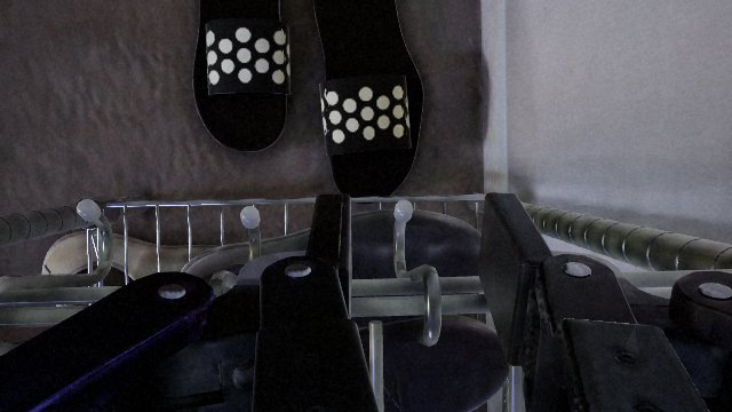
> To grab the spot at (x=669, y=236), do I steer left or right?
Right.
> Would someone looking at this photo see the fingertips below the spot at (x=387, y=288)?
No.
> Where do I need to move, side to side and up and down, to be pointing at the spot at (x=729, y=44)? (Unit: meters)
0.163 meters to the right, then 0.030 meters up.
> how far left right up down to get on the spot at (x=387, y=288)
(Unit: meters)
0.006 meters to the left, then 0.020 meters down.
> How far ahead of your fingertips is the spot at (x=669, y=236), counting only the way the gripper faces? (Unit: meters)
0.129 meters.
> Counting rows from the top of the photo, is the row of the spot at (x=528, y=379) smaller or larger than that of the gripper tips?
Larger.
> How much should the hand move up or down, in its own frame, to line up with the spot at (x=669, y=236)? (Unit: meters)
0.054 meters down.
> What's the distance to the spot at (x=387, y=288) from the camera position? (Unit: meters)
0.158 meters.
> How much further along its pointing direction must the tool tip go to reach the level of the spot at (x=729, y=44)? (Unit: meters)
0.167 meters.
